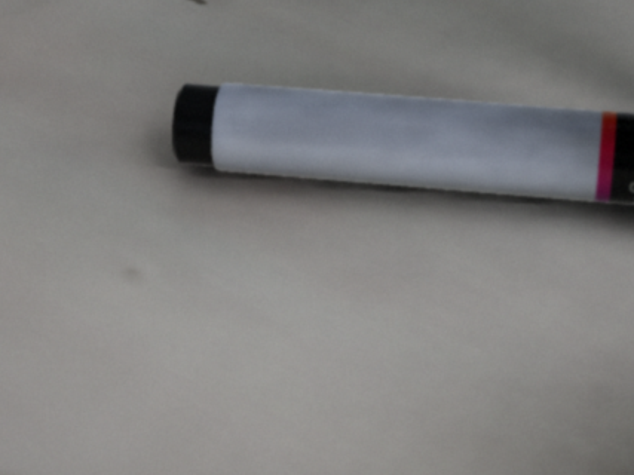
Could you check if the spot at (236,312) is closer to the camera than 70 centimeters? Answer yes or no.
Answer: Yes
the spot at (542,92) vs the spot at (524,330), which is further away
Answer: The spot at (542,92)
Report the depth value at the spot at (309,66). Give it in centimeters.
Answer: 37.5 centimeters
Roughly how far is the spot at (236,312) from the spot at (524,330) in the actual scene in centimeters?
Answer: 4.2 centimeters
depth of the spot at (82,294)
Give it in centimeters.
Answer: 30.6 centimeters
how far is the spot at (309,66) from the spot at (618,97) in real life
Give it in centimeters.
Answer: 5.6 centimeters
Tell me how far into the scene the spot at (618,97) sits, measured from the camera. Give it in centimeters.
Answer: 36.6 centimeters
